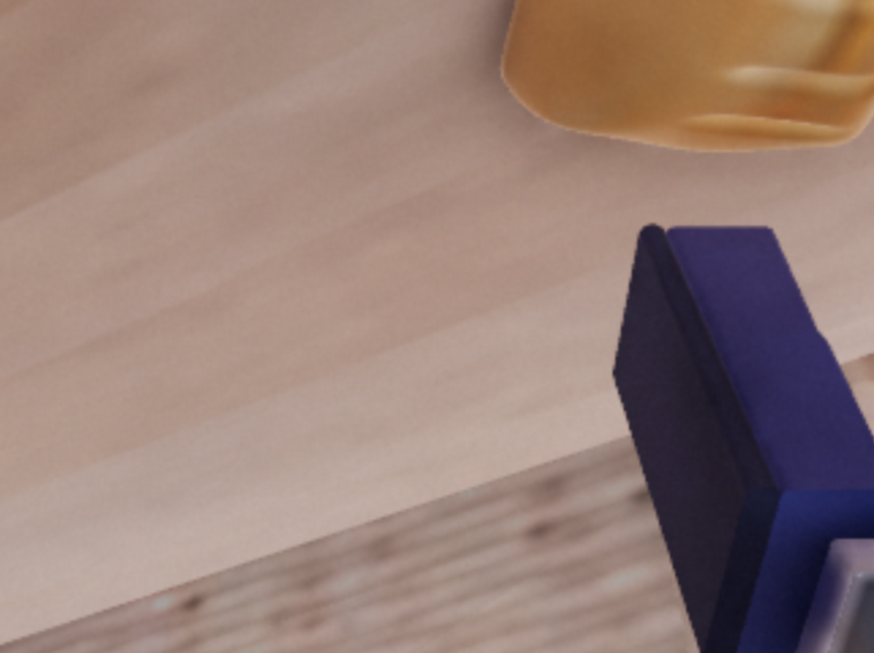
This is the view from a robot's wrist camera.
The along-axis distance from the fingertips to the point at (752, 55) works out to 4.9 cm.
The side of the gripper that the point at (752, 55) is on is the right.
